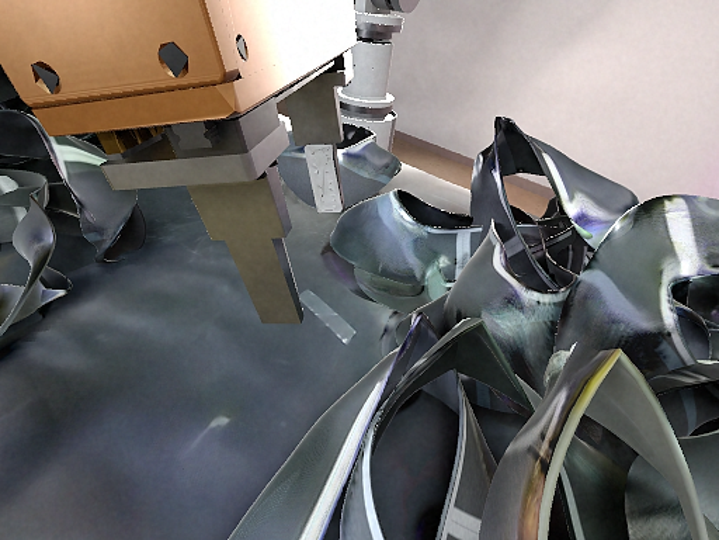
At what distance from the camera does point (516, 253) appear?
325 millimetres
distance camera point (73, 525)
189 millimetres
How far away does point (495, 515) sit from the point where this was shot?
132 millimetres
which is deeper point (313, 383) or point (225, 176)
Point (313, 383)
